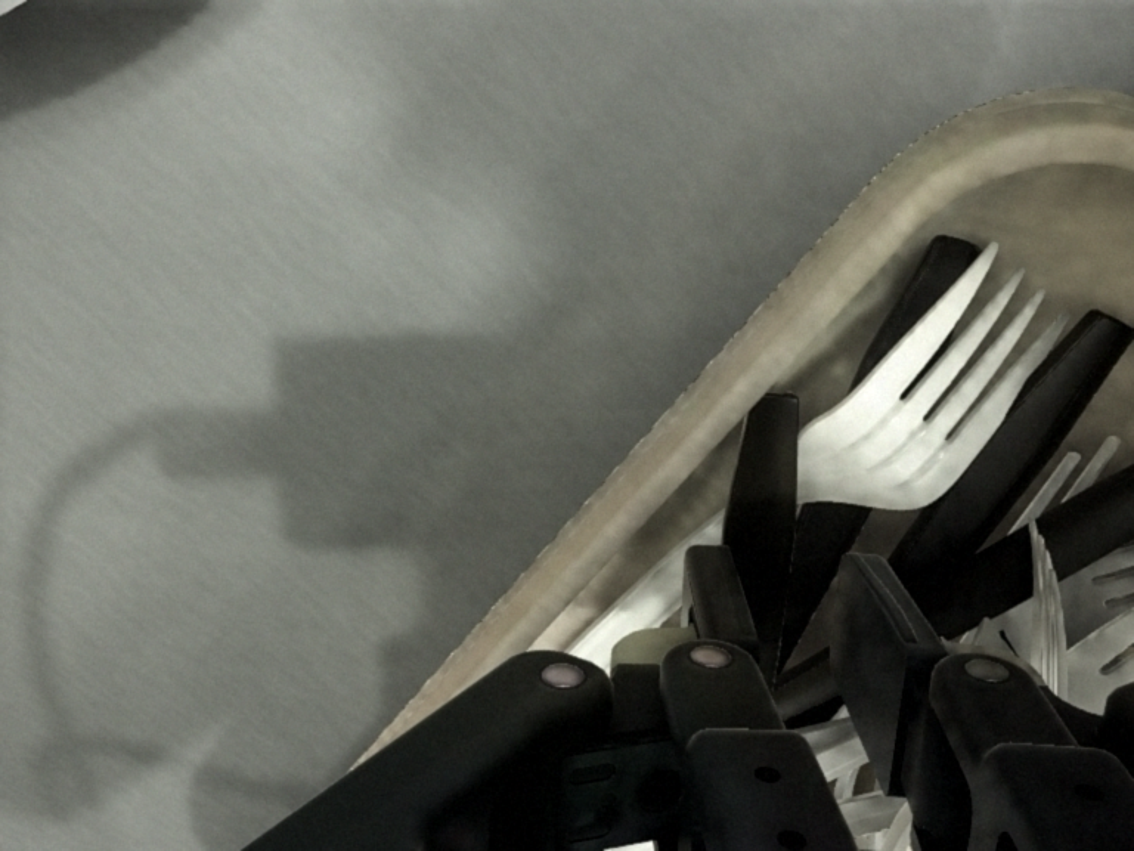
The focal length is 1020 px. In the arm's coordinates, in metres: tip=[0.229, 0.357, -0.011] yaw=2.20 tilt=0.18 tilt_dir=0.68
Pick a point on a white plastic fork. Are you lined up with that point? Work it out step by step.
White plastic fork: pixel (861, 442)
Spot straight below the gripper: (768, 567)
Error right in the picture ≈ 0.012 m
Error up in the picture ≈ 0.026 m
Picture right, in the arm's axes = (cos(yaw), sin(yaw)) = (cos(2.20), sin(2.20)) = (-0.589, 0.808)
Picture up, in the arm's axes = (-sin(yaw), cos(yaw)) = (-0.808, -0.589)
Move = error right × picture right + error up × picture up = 0.012 × (-0.589, 0.808) + 0.026 × (-0.808, -0.589) = (-0.028, -0.006) m
New position = tip + move = (0.229, 0.357) + (-0.028, -0.006) = (0.201, 0.351) m
Distance to move = √((-0.028)² + (-0.006)²) = 0.029 m
Lined up (within 0.02 m)? 0.029 ≥ 0.02, so no
